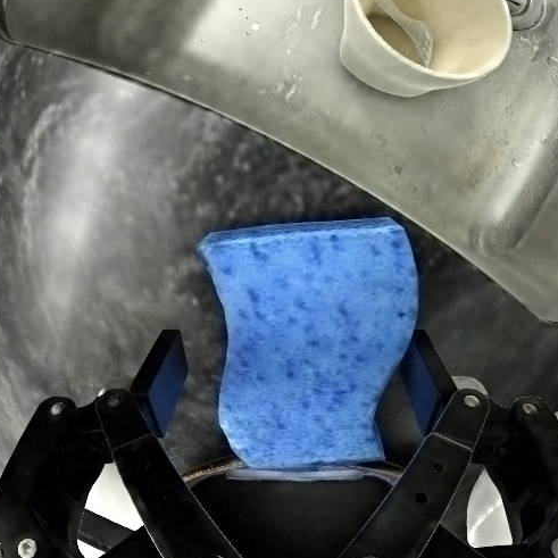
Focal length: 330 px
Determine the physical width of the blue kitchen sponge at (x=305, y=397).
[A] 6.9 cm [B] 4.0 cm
[A] 6.9 cm
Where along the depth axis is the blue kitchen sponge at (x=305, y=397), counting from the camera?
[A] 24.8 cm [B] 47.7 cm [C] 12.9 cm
[C] 12.9 cm
